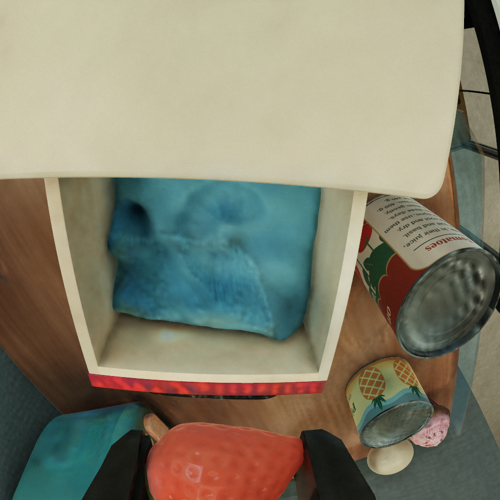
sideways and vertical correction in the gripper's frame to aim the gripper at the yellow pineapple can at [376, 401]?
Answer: 11.6 cm right, 9.5 cm down.
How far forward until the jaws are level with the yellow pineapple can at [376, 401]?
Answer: Roughly 9.7 cm.
